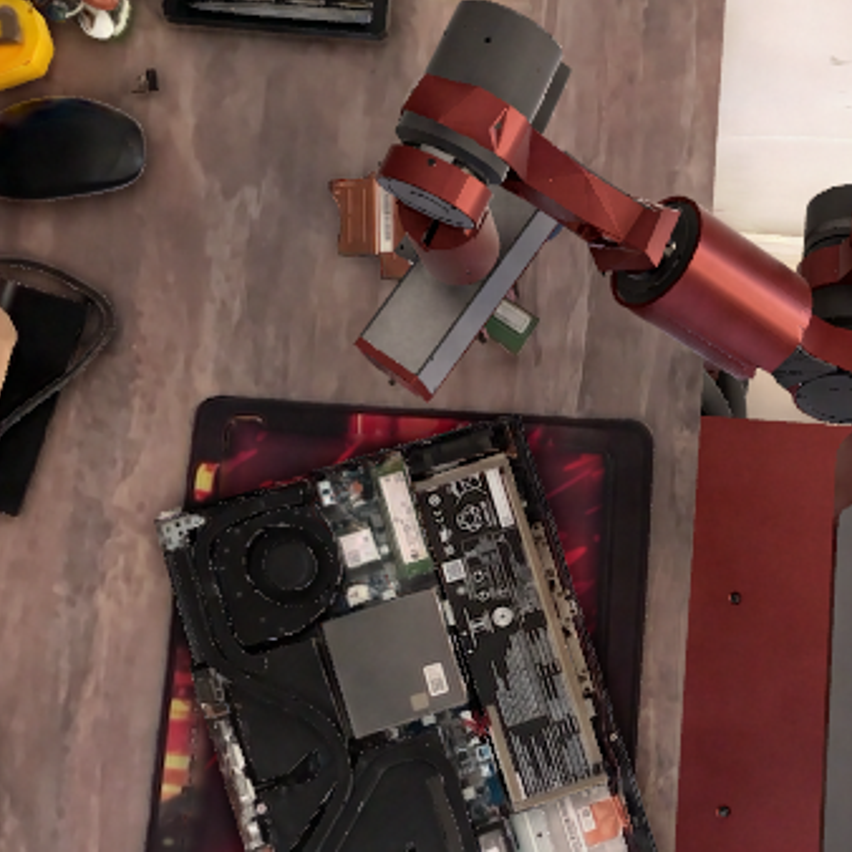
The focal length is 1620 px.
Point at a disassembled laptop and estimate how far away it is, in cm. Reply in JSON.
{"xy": [497, 578], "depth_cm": 108.2}
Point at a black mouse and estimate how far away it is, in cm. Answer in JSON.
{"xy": [92, 160], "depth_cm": 112.9}
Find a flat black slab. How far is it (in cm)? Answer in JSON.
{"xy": [28, 311], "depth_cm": 112.5}
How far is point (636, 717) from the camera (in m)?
1.089
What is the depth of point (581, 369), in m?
1.135
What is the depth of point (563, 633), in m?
1.090
